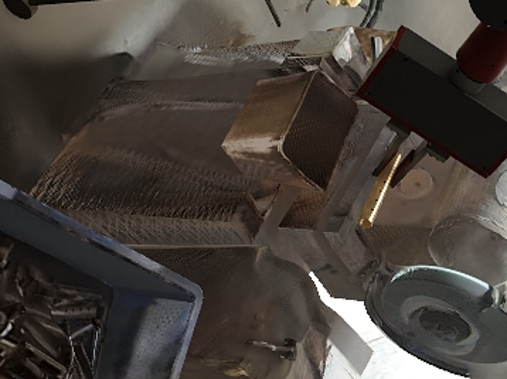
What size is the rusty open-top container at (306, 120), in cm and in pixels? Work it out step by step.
Actual size ~ 19.9 cm
Opposite edges: (269, 180), (314, 69)
Size in the image = sqrt((314 - 269)**2 + (180 - 69)**2) = 120 px
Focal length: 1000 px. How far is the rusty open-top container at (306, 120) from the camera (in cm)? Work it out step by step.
Distance from the camera = focal length * actual size / size in the image = 1000 * 19.9 / 120 = 165.8 cm
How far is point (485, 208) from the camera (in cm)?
150.9
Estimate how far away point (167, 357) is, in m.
1.117
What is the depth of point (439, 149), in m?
1.006
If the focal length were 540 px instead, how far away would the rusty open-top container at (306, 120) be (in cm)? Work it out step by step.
Distance from the camera = focal length * actual size / size in the image = 540 * 19.9 / 120 = 89.5 cm
